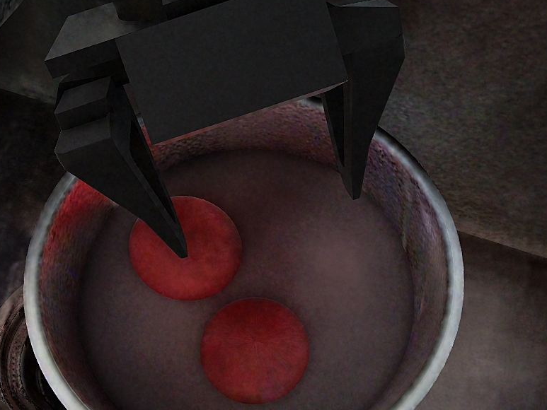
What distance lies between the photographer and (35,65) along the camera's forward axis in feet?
1.45

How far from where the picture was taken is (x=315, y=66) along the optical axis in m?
0.12

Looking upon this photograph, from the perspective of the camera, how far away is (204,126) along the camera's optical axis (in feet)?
0.37

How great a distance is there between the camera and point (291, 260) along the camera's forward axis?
33.3 centimetres

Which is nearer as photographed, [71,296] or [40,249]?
[40,249]

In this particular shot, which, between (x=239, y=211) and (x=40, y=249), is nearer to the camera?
(x=40, y=249)

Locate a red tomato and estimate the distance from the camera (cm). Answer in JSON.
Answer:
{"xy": [265, 349], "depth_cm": 29.2}

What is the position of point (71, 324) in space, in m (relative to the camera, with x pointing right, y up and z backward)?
(-0.110, -0.065, -0.303)

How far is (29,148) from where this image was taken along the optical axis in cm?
43.2

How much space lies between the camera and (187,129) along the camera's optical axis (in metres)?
0.11

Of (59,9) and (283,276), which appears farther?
(59,9)

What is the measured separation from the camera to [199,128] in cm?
11.4

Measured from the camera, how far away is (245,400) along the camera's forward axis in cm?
28.9

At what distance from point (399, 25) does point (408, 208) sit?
156 millimetres

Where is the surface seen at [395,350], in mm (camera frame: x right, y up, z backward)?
(65, -79, -305)

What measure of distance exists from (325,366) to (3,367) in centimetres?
20.8

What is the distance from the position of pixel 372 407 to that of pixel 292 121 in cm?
17.4

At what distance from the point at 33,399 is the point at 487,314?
29.4cm
